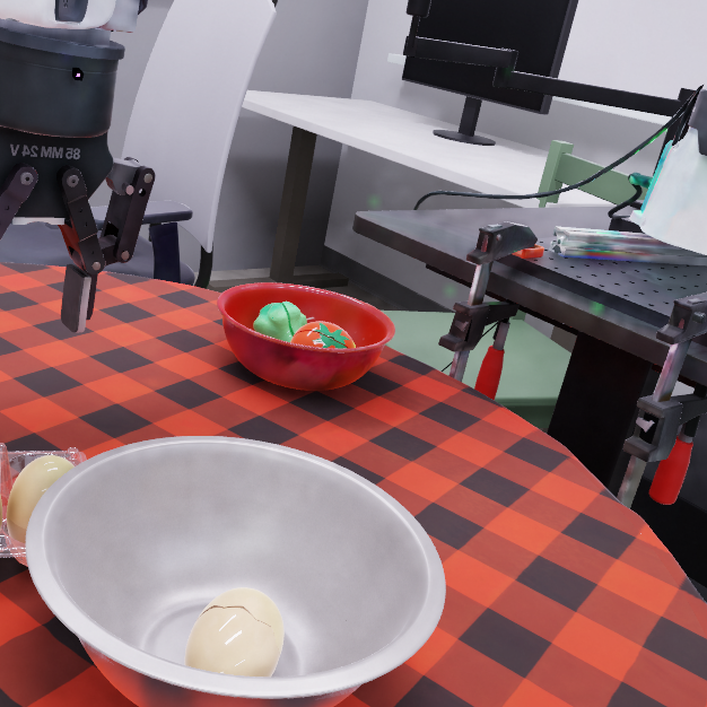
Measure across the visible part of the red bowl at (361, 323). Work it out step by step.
Physical size ≈ 13.9 cm
Opposite edges: (222, 321), (380, 353)
Size in pixels = sqrt((380 - 222)^2 + (353 - 321)^2) = 161 px
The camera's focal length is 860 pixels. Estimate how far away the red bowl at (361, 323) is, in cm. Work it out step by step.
Depth = focal length * physical size / size in pixels = 860 * 13.9 / 161 = 74.2 cm
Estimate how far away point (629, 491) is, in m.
0.723
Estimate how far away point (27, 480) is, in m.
0.457
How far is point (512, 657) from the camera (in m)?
0.474
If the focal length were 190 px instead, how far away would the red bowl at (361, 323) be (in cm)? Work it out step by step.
Depth = focal length * physical size / size in pixels = 190 * 13.9 / 161 = 16.4 cm
